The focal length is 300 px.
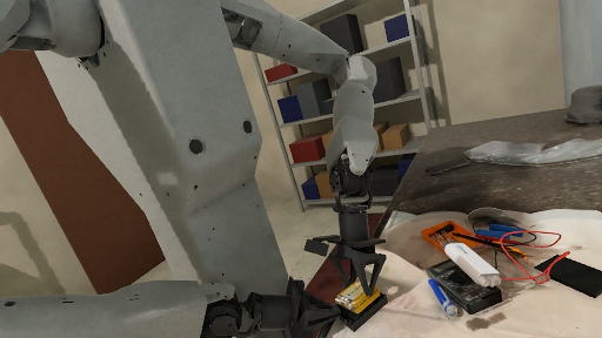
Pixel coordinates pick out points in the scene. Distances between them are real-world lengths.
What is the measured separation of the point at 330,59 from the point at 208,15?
41.9 cm

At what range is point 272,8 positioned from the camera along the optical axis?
2.413ft

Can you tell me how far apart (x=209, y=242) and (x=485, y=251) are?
567 mm

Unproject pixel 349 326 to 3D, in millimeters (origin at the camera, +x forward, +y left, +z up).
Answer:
(548, -88, -287)

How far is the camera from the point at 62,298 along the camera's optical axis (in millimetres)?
382

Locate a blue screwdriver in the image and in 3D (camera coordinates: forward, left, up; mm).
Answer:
[450, 306], at (509, -252, -232)

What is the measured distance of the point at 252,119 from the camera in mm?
583

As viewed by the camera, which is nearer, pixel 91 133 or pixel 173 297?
pixel 173 297

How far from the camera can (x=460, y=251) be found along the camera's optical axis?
588mm

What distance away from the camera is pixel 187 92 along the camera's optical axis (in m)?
0.477

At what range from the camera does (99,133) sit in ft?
1.958

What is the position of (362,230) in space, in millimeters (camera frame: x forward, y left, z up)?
(574, -117, -117)

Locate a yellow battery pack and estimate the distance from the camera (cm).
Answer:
(348, 296), 57.5 cm

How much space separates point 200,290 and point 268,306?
0.118 meters

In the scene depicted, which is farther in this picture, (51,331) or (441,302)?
(441,302)

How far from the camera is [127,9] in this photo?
0.414 meters

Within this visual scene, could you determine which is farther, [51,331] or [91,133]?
[91,133]

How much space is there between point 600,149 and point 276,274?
102.1 cm

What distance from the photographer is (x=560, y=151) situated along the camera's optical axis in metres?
0.969
